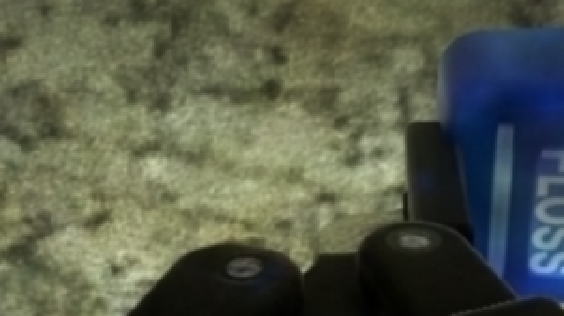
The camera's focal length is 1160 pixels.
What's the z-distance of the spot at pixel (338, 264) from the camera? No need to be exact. 13 centimetres
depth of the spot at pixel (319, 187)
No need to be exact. 25 centimetres
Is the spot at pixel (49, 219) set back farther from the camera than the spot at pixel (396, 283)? Yes
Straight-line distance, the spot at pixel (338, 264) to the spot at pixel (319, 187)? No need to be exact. 12 centimetres
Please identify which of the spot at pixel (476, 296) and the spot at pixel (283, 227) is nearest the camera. The spot at pixel (476, 296)
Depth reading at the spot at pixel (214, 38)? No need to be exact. 23 centimetres
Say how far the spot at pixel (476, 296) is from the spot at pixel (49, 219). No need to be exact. 16 centimetres
